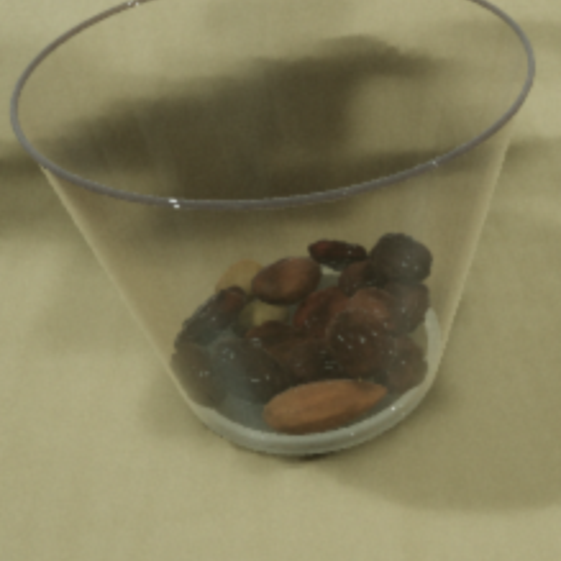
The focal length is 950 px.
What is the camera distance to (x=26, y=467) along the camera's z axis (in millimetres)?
189

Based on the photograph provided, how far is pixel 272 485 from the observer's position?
178mm

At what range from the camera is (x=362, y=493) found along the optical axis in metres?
0.174

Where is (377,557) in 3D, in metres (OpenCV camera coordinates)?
(0.017, 0.045, 0.164)

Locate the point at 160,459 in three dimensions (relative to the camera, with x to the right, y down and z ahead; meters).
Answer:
(-0.022, 0.033, 0.186)

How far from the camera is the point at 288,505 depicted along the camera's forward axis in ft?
0.571

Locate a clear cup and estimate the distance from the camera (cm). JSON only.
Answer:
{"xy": [165, 129], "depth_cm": 19.9}

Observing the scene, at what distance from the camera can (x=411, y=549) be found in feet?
0.538

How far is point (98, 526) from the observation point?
176mm

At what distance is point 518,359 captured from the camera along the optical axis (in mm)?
195

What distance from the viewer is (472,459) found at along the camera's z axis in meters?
0.177

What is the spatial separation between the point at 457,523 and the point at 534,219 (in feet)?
0.301
